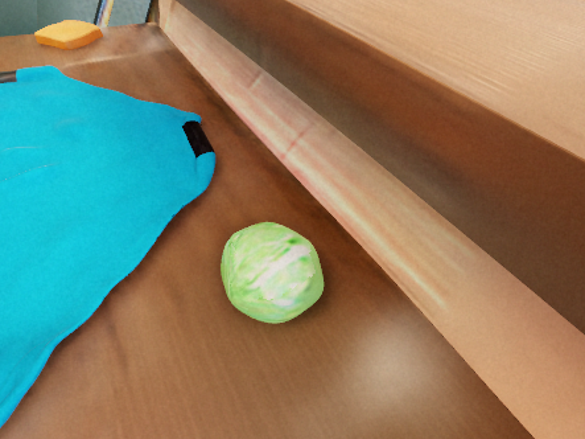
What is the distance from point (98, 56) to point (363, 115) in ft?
1.291

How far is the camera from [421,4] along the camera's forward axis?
0.315 ft

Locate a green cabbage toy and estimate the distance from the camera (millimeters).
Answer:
[270,251], 139 millimeters

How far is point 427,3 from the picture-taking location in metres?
0.098

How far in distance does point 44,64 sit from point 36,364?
0.349m

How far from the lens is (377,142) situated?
0.252 feet

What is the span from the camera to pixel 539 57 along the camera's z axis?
0.073 meters

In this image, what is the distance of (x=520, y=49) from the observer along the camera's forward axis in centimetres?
7.5

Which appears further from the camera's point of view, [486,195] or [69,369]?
[69,369]

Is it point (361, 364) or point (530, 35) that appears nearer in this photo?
point (530, 35)

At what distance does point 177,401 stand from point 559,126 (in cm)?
16.0

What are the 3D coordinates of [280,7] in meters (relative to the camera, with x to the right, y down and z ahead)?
(-0.004, -0.068, 0.088)

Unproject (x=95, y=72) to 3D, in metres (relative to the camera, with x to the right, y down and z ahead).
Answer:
(-0.224, -0.165, 0.297)

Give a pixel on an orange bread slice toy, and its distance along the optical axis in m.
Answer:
(73, 35), 0.325 m

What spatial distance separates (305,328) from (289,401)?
0.035 m

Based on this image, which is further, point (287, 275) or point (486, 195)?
point (287, 275)

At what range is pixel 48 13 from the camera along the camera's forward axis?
0.470m

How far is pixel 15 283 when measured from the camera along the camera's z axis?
0.463 ft

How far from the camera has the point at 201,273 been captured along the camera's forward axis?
16.1 cm
